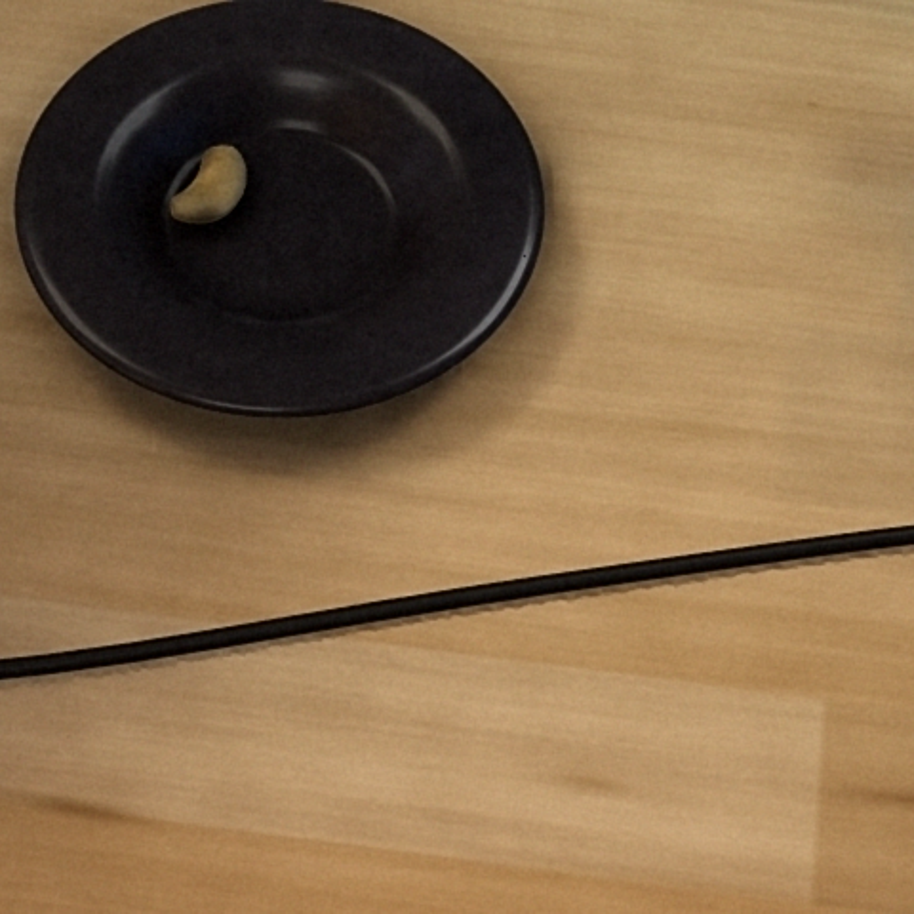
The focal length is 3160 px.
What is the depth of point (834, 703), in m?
0.630
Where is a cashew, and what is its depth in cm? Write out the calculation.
Location: (227, 162)
Opposite edges: (196, 176), (235, 204)
Span in pixels = √((235 - 196)² + (204 - 176)²) = 48 px
Real span ≈ 1.0 cm
Depth = focal length · real span / span in pixels = 3160 · 1.0 / 48 = 65.8 cm
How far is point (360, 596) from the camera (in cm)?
63.7
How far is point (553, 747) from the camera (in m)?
0.622
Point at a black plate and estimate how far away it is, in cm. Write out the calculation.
Location: (288, 294)
Opposite edges: (13, 209), (544, 209)
Span in pixels = 544 - 13 = 531 px
Real span ≈ 11.1 cm
Depth = focal length · real span / span in pixels = 3160 · 11.1 / 531 = 66.1 cm
